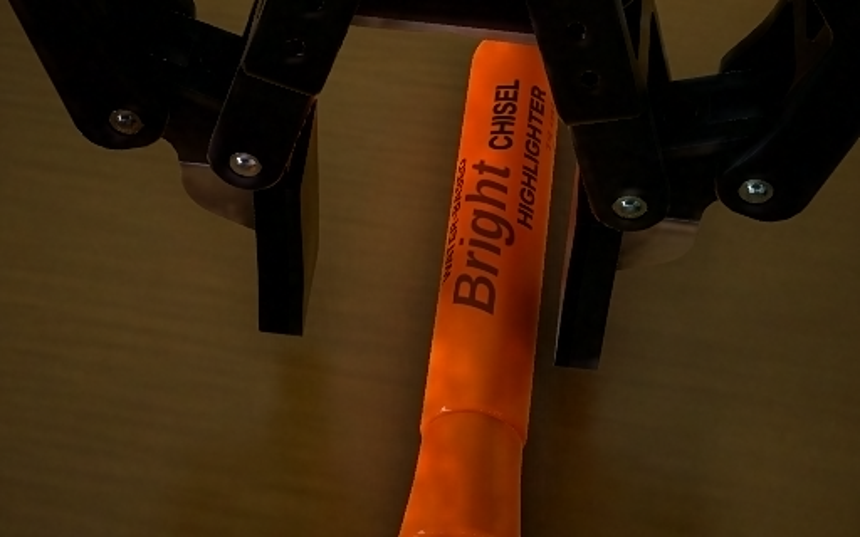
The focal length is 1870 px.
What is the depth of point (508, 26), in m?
0.261
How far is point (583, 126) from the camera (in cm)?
26.9
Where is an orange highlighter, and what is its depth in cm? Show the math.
Pixel: (494, 376)
Edge pixels: (446, 236), (545, 248)
Size in the image = √((545 - 446)² + (248 - 236)²) = 100 px
True size ≈ 1.8 cm
Depth = focal length × true size / size in the image = 1870 × 1.8 / 100 = 33.7 cm
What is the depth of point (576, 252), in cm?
29.3
